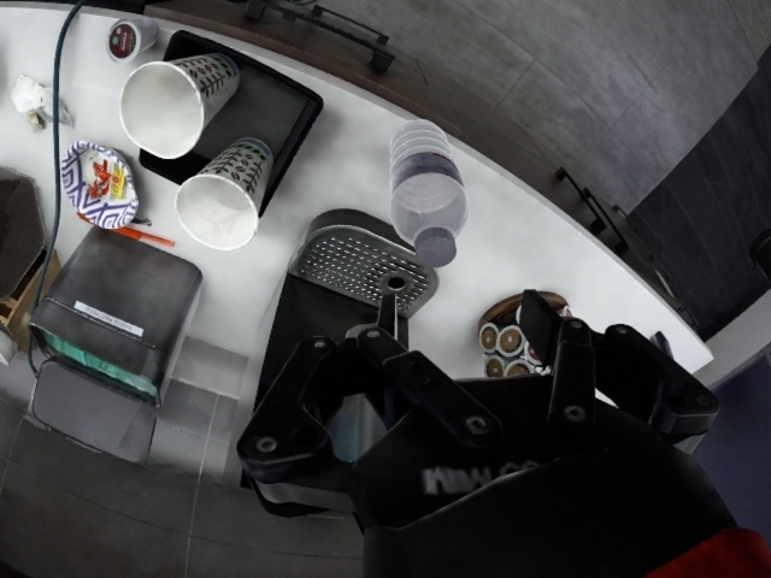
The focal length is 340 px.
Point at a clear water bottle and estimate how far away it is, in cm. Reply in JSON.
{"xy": [433, 183], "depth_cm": 23.5}
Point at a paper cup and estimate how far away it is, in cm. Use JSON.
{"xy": [237, 194], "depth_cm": 36.7}
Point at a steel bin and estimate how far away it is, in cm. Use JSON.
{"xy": [93, 304], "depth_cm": 36.0}
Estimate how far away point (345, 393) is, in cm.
11.9
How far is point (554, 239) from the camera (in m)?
0.458
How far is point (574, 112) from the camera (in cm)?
105.3
